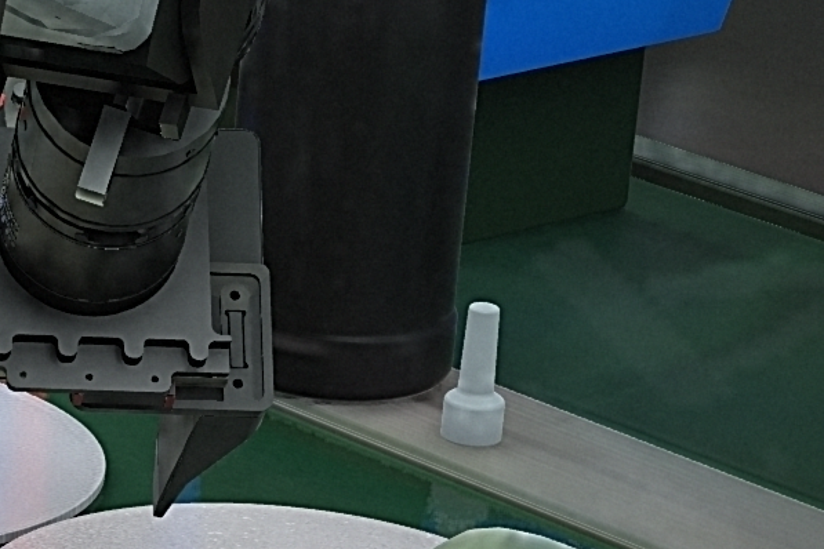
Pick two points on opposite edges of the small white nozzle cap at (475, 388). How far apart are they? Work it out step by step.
Real size ≈ 5.2 cm
Opposite edges: (469, 446), (484, 302)
Apparent size = √((484 - 469)² + (446 - 302)²) = 145 px
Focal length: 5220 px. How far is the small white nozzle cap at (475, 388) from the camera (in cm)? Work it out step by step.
Depth = focal length × real size / apparent size = 5220 × 5.2 / 145 = 187.2 cm
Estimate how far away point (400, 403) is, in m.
1.92
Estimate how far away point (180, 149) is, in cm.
148.8
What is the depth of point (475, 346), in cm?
186.7
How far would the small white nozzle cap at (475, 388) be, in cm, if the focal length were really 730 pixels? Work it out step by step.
Depth = focal length × real size / apparent size = 730 × 5.2 / 145 = 26.2 cm
